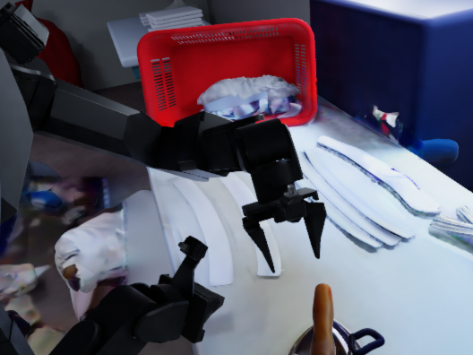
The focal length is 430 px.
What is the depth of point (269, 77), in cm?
153.1
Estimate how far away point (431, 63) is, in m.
1.103
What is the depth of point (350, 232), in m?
0.931
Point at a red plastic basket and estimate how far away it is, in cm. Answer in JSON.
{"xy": [202, 59], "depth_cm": 161.4}
